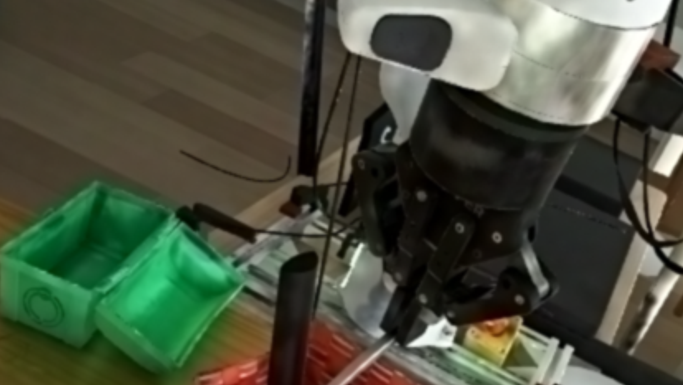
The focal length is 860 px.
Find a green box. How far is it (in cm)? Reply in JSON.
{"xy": [80, 268], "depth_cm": 74.0}
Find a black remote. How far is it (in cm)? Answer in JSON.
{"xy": [297, 321], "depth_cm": 59.5}
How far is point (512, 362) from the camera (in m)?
1.30
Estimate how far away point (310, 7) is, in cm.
144.5
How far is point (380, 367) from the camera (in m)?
0.64
